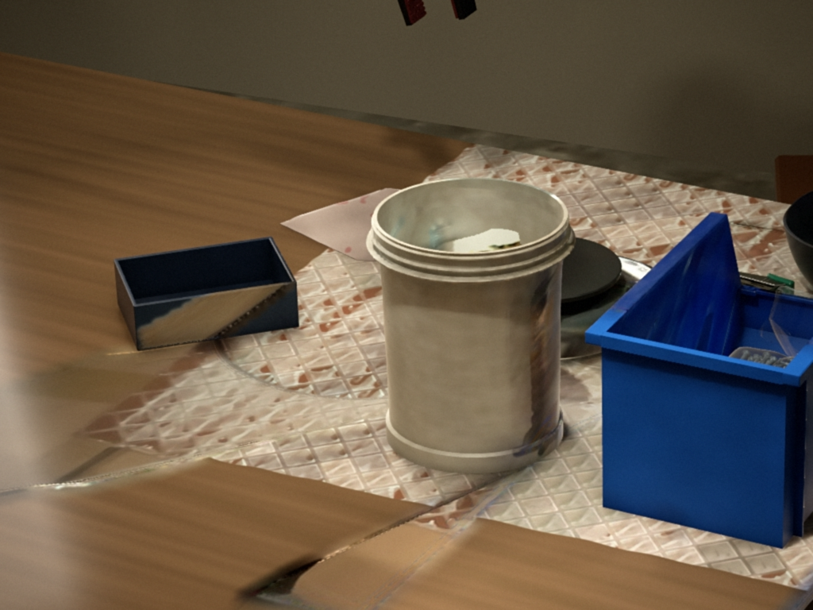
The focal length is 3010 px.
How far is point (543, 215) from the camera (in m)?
2.17
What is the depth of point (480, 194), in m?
2.19
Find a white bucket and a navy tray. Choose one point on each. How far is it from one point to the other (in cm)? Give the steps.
White bucket: at (491, 257), depth ≈ 207.4 cm
Navy tray: at (221, 285), depth ≈ 244.2 cm
Offset across the image ≈ 20.9 cm
Depth offset = 244.2 - 207.4 = 36.8 cm
Distance = √(offset across the image² + depth offset²) = √(20.9² + 36.8²) = 42.3 cm
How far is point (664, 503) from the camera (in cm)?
208.3
